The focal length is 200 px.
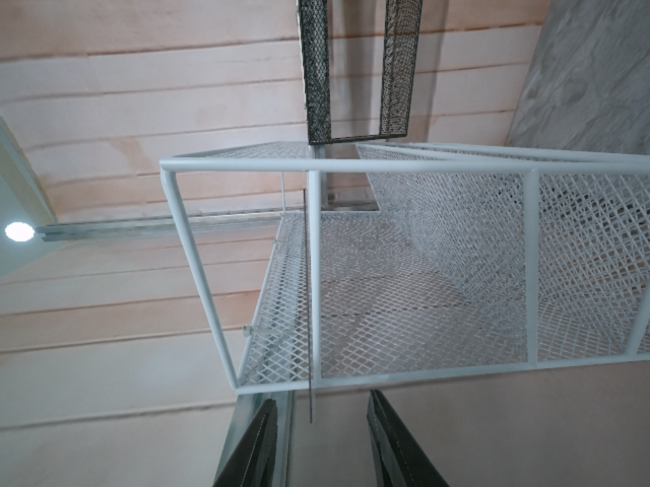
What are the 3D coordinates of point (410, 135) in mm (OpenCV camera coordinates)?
(170, -214, 396)

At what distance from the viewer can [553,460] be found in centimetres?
11.4

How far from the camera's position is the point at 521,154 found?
5.19 inches

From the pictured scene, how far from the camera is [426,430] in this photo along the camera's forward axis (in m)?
0.129

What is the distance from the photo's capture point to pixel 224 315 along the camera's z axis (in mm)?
224

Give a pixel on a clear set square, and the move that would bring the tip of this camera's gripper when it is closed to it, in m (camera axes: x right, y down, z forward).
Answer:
(312, 390), offset (-0.005, 0.009, 0.021)

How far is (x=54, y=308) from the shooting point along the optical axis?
0.253 m

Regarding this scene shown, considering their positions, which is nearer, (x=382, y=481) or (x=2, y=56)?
(x=382, y=481)

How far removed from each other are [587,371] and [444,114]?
41.7 cm

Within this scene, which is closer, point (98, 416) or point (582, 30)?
point (98, 416)

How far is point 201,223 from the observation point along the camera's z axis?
420 mm

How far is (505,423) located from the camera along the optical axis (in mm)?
129

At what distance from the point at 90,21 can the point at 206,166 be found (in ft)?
1.711

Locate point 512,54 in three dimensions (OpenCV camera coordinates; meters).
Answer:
(0.324, -0.327, 0.345)

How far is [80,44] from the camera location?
32.0 centimetres

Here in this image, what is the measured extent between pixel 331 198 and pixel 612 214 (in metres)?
0.413

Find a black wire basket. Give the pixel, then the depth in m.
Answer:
[414, 48], 0.222 m

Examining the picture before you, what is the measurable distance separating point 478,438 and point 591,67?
461mm

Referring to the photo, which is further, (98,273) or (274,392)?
(98,273)

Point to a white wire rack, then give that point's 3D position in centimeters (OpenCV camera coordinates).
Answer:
(213, 158), at (-3.4, -2.6, 6.1)
